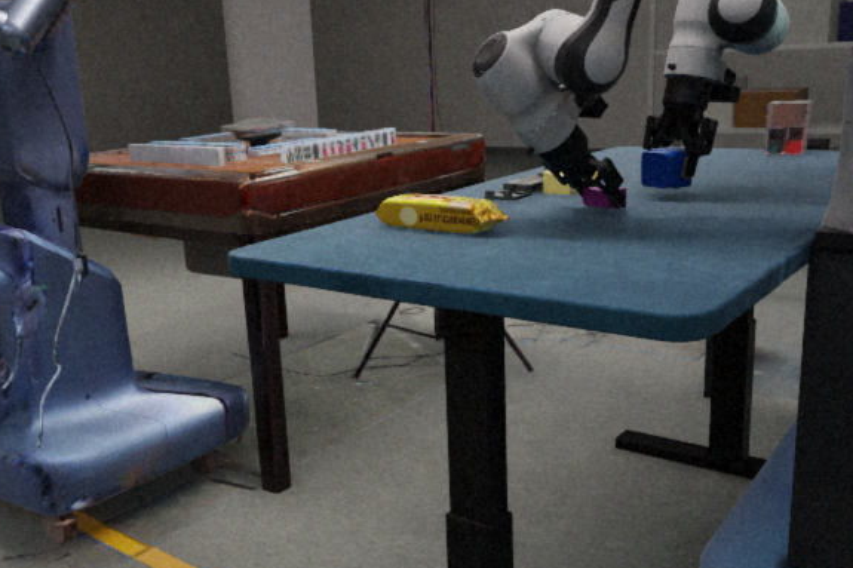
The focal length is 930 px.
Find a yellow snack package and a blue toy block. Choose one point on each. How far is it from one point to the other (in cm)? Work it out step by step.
Yellow snack package: pixel (419, 212), depth ~ 144.1 cm
Blue toy block: pixel (662, 165), depth ~ 157.0 cm
Difference across the image ~ 42.5 cm
Depth difference = 157.0 - 144.1 = 12.9 cm
Distance = sqrt(difference across the image**2 + depth difference**2) = sqrt(42.5**2 + 12.9**2) = 44.4 cm
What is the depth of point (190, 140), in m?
2.721
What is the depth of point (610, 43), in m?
1.266
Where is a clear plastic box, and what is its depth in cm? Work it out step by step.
Location: (779, 135)
Edges: (765, 125), (808, 129)
Size in the image = sqrt((808 - 765)**2 + (129 - 125)**2) = 43 px
Physical size ~ 9.0 cm
Distance = focal length * physical size / size in the image = 930 * 9.0 / 43 = 194.7 cm
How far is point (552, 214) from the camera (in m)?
1.524
